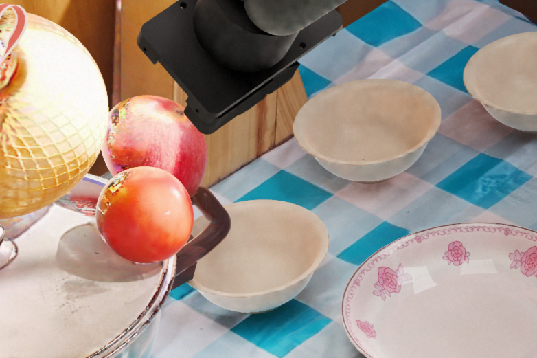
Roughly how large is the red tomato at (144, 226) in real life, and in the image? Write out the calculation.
Physical size ≈ 6.7 cm
Opposite edges: (144, 166), (144, 263)
Apparent size = 263 − 166 = 97 px
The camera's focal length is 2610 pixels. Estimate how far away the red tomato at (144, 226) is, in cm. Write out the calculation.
Distance = focal length × physical size / apparent size = 2610 × 6.7 / 97 = 180.3 cm
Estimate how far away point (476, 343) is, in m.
1.832
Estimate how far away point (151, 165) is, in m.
1.848
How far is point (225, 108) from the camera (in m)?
1.417
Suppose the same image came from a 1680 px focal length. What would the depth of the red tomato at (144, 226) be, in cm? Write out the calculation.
Distance = focal length × physical size / apparent size = 1680 × 6.7 / 97 = 116.0 cm
